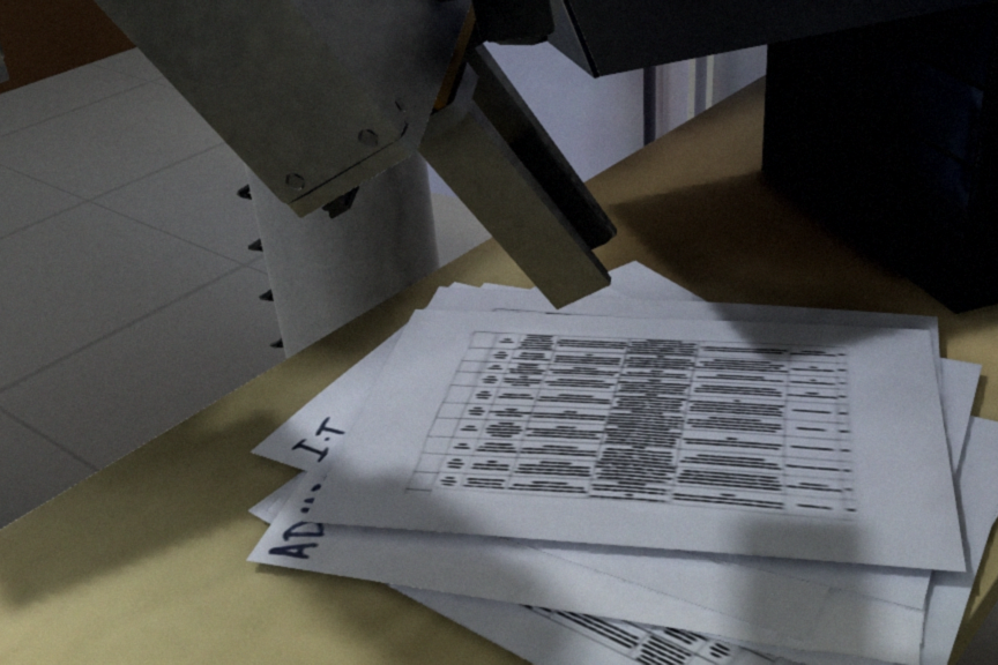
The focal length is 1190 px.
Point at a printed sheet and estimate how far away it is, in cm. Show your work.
Position in the image: (471, 426)
Opposite edges: (362, 406), (948, 451)
Span in pixels = sqrt((948 - 362)**2 + (451 - 406)**2) = 588 px
True span ~ 33.0 cm
Depth = focal length * true span / span in pixels = 1190 * 33.0 / 588 = 66.8 cm
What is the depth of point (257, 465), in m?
0.689
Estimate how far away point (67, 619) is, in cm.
59.2
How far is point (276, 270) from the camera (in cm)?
106.1
